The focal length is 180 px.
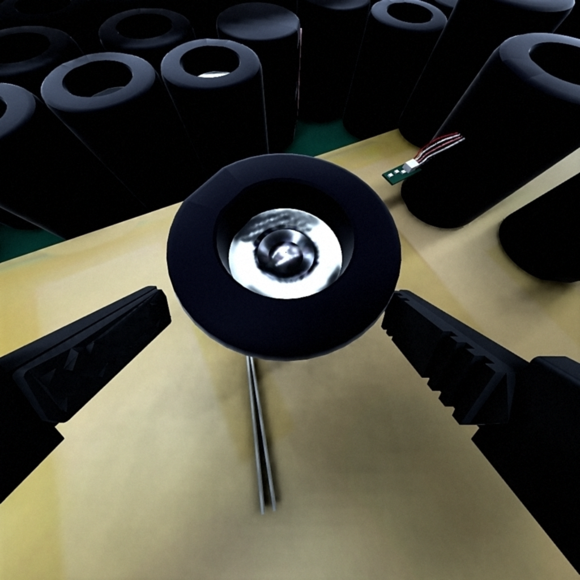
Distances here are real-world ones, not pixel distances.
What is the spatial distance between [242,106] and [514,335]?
32.1 cm

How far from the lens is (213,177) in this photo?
0.239 feet

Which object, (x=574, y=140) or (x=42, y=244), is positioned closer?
(x=574, y=140)

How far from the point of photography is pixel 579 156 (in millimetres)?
243

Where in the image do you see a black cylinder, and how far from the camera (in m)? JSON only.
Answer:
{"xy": [87, 87], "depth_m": 0.155}

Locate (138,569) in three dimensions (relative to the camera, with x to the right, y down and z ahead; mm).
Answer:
(-93, 171, 108)

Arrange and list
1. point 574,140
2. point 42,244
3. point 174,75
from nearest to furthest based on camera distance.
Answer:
point 574,140 → point 174,75 → point 42,244

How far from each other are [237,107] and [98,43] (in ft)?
0.674

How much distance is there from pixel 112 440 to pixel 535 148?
1.168ft

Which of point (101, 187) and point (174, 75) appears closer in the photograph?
point (174, 75)

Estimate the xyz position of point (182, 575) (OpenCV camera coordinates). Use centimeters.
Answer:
(-6.6, 17.5, 10.8)

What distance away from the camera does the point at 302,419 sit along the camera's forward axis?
0.136 m

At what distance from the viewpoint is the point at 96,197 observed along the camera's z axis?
172 mm

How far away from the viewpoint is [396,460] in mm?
129

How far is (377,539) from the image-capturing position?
11.6cm

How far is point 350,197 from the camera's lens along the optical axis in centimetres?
7.0

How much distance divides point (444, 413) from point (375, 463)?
0.222 feet

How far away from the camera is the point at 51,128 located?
0.137 m
